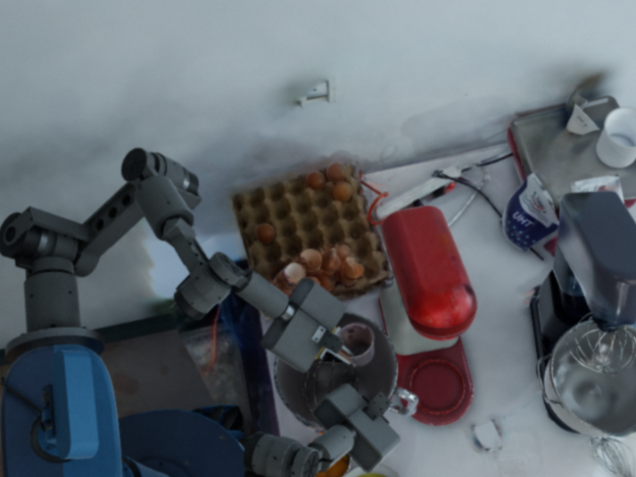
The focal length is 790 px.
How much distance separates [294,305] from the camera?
1316 mm

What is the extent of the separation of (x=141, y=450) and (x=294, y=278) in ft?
2.73

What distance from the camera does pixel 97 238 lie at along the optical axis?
1492 millimetres

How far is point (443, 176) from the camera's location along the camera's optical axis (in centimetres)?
180.4

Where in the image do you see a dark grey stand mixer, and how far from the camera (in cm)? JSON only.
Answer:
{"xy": [588, 246], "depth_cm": 133.2}

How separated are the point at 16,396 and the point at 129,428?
0.94 metres

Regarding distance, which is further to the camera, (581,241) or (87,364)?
(581,241)

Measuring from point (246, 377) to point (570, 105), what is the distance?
1135 mm

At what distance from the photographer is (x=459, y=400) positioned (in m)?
1.59

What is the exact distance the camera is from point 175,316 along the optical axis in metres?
2.49

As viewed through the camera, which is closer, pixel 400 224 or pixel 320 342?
pixel 320 342

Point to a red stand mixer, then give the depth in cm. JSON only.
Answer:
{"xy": [436, 363], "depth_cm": 163.2}

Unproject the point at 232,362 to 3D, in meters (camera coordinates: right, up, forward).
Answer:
(-0.270, -0.392, 2.484)

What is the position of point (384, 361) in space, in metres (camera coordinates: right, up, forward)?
(0.131, -0.240, 1.530)

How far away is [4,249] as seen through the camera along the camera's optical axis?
142.7 centimetres

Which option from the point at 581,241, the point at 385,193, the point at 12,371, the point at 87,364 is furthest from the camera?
the point at 385,193

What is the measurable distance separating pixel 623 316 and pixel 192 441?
126.7 cm

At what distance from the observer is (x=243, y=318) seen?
2.21m

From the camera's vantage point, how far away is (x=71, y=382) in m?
1.10
